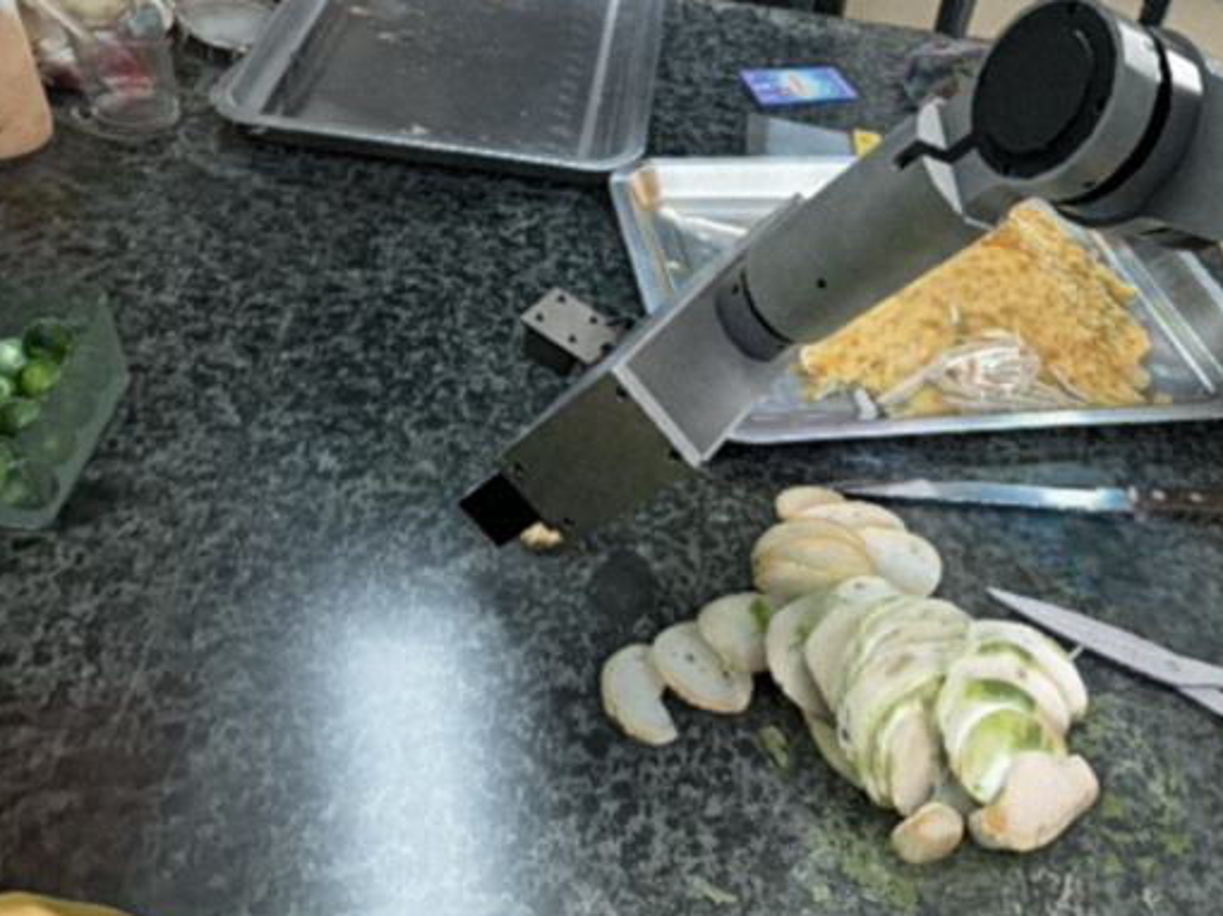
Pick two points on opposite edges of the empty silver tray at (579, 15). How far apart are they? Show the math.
Real size ≈ 27.9 cm
Edge pixels: (273, 16), (657, 67)
Size in pixels = √((657 − 273)² + (67 − 16)²) = 387 px
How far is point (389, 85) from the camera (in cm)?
82.8
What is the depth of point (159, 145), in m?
0.741
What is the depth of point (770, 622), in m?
0.513
